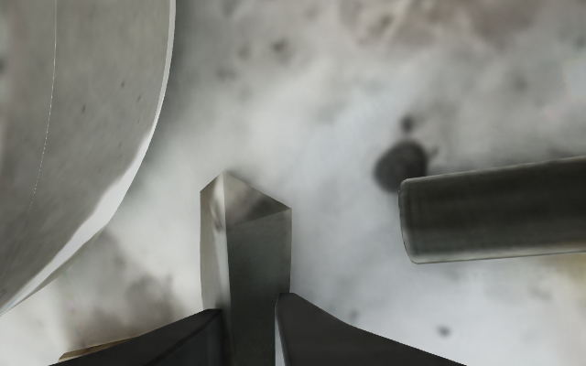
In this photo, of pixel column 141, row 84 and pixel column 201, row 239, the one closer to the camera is pixel column 141, row 84.
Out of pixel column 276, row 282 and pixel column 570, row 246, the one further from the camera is pixel column 276, row 282.
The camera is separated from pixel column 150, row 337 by 5.9cm.
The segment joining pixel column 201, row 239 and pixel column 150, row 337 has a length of 2.8cm.
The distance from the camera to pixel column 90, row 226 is 7.0cm.
